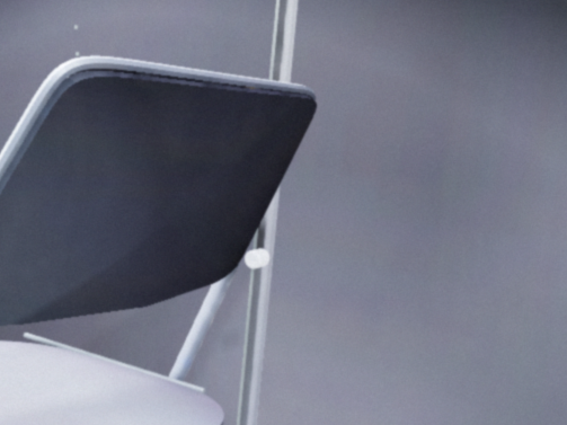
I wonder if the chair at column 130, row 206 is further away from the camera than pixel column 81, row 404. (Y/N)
N.

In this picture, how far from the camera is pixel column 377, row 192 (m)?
1.48 m.

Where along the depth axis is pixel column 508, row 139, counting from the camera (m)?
1.37 m.

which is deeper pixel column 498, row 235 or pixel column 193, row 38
Pixel column 193, row 38.

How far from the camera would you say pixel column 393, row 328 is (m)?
1.48 m.

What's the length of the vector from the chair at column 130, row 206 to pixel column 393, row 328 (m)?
0.75 m.

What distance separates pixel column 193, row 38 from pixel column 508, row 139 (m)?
0.61 m.

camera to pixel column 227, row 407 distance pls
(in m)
1.65 m.

